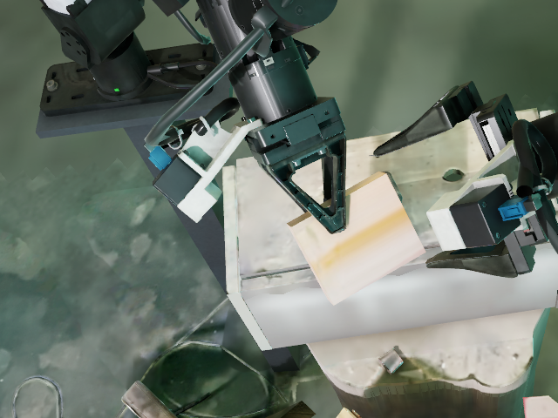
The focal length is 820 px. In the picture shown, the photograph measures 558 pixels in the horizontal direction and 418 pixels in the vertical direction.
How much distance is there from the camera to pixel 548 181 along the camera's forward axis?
0.53m

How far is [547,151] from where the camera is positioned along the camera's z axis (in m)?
0.55

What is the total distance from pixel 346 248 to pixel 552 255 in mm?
215

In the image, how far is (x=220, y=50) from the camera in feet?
2.02

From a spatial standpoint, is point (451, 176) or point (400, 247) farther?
point (451, 176)

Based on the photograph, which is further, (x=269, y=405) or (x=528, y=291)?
(x=269, y=405)

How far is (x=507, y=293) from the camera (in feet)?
2.63

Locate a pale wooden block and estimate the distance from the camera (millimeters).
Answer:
[350, 254], 650 millimeters

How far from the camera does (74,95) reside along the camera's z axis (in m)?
0.92

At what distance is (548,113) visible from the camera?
2.595ft

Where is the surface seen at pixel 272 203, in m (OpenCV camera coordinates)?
(-0.006, -0.006, 0.806)

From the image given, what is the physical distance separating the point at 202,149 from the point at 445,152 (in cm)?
27.4

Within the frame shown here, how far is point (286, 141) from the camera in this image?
604 mm

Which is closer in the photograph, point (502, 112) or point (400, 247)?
point (502, 112)

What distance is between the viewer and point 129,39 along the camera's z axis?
0.86 meters

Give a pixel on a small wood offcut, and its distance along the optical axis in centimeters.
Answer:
(391,360), 83.5 centimeters

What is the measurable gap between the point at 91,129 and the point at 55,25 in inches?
5.21

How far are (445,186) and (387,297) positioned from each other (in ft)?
0.39

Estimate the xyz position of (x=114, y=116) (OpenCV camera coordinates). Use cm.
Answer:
(-18.0, -10.2, 90.3)
